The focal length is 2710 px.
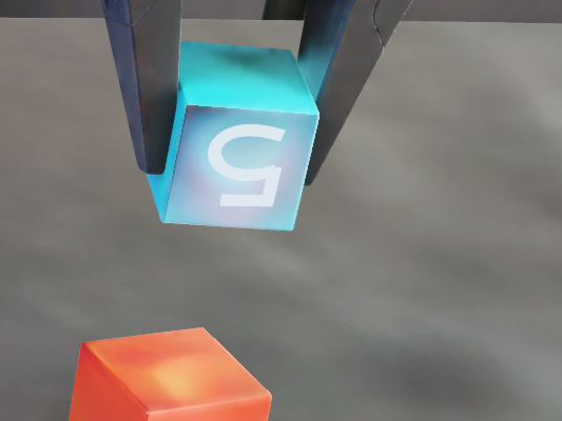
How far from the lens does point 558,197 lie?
0.75 m

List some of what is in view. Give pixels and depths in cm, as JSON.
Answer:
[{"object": "cyan block", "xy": [256, 108], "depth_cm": 57.5}]

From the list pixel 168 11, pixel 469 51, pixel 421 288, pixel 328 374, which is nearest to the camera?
pixel 168 11

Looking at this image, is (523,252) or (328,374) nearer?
(328,374)

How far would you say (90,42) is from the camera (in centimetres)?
79.0

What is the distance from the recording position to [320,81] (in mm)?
585

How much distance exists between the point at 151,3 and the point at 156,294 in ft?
0.36

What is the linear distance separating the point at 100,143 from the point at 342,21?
0.16m

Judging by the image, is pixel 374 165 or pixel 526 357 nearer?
pixel 526 357

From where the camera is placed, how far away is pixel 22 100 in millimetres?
744

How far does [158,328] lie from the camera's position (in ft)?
2.10

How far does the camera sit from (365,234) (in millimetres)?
705

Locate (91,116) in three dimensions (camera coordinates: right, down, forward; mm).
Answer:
(-52, -26, 743)

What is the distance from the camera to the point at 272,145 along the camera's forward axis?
581mm

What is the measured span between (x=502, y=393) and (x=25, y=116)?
169 millimetres

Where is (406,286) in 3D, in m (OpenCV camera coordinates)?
(0.032, 0.019, 0.682)

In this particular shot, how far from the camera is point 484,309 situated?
677 mm

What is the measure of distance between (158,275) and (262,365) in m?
0.05
